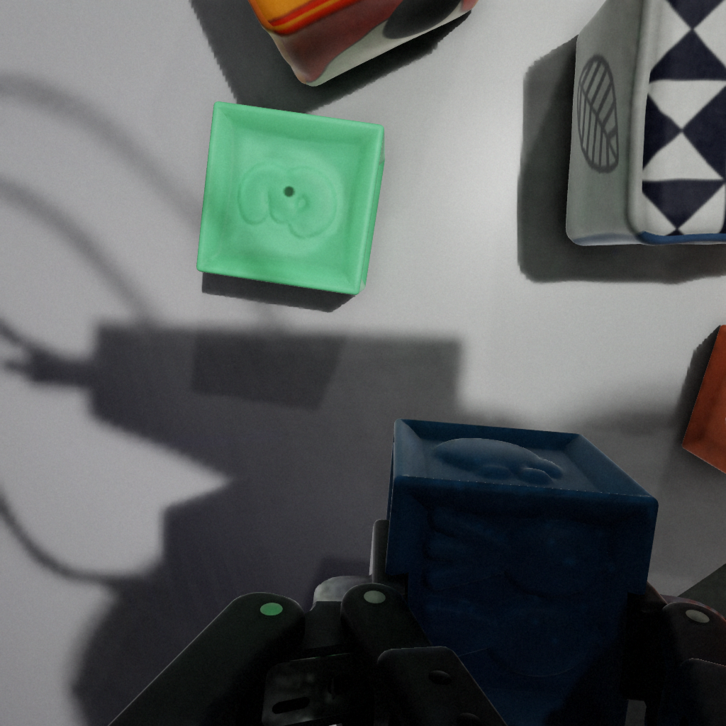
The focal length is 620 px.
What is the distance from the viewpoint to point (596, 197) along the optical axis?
0.20 m

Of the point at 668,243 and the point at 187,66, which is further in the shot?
the point at 187,66

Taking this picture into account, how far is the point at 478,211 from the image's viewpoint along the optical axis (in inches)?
9.77

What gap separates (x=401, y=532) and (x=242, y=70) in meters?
0.20

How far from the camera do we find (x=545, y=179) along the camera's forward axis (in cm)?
24.5

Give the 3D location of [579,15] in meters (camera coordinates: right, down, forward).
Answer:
(0.083, -0.132, 0.236)

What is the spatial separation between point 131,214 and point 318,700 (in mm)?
208

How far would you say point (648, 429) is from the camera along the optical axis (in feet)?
0.85

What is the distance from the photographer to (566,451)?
168 millimetres

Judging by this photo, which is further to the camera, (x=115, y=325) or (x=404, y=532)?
(x=115, y=325)

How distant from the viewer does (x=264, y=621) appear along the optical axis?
10.5 cm

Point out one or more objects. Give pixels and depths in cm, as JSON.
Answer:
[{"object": "green cube", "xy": [295, 208], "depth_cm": 20.1}]

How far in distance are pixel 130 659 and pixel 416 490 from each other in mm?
227

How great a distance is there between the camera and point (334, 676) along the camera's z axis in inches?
4.26

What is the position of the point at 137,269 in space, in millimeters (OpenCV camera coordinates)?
(-94, -39, 258)

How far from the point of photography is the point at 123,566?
278 mm

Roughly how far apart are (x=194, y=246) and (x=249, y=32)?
0.281ft

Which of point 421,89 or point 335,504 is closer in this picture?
point 421,89
